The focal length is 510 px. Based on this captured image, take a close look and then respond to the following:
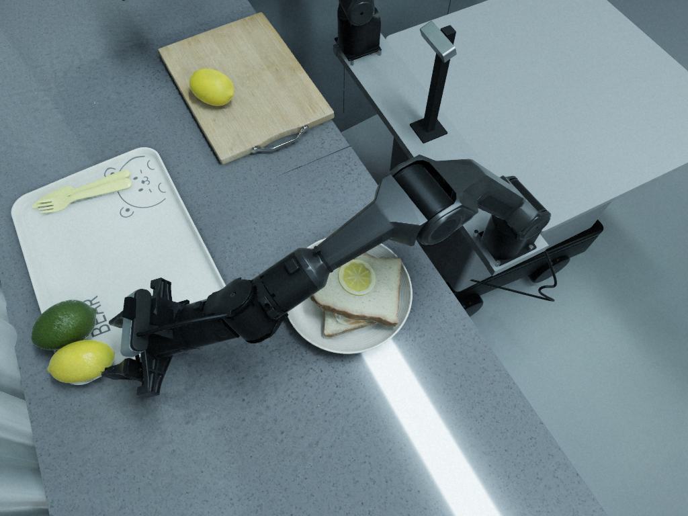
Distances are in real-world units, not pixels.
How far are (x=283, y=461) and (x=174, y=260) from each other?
1.181ft

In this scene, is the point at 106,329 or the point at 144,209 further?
the point at 144,209

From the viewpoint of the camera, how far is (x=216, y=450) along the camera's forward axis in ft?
2.27

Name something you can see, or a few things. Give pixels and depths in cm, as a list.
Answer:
- wooden cutting board (250, 117): 94.7 cm
- yellow lemon slice (357, 277): 74.8 cm
- light yellow fork (62, 203): 86.8 cm
- bread slice (385, 310): 73.8 cm
- dark green fruit (56, 334): 70.4 cm

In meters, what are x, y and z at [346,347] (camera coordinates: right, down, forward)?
(0.003, 0.132, 0.747)

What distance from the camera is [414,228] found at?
0.59 m

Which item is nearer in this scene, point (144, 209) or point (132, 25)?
point (144, 209)

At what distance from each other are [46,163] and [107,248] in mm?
230

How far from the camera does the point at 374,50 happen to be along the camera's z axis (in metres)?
1.18

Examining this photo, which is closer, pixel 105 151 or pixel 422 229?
pixel 422 229

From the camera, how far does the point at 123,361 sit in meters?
0.64

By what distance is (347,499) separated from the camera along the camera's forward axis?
2.187ft

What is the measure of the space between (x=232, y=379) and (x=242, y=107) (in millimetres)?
512

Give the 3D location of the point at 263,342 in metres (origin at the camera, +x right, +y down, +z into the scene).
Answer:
(-0.122, 0.128, 0.764)

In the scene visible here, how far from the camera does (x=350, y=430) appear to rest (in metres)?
0.71

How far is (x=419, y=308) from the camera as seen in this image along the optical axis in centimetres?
79.2

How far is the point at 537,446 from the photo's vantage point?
699mm

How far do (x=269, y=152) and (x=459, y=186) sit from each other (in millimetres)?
437
